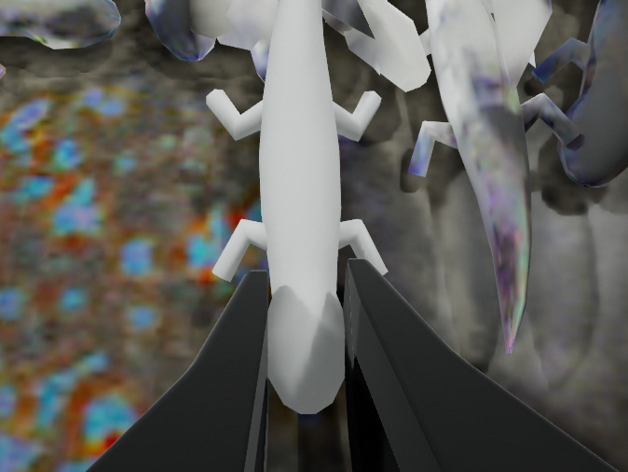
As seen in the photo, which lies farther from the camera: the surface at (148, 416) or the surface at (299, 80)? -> surface at (299, 80)
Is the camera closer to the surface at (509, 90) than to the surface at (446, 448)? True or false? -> False
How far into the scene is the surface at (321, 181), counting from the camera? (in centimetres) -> 12.1
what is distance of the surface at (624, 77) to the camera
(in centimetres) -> 14.2
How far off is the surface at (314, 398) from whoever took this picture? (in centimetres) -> 11.5
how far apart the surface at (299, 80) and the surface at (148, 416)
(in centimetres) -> 6.9
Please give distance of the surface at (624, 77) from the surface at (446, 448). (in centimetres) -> 10.2
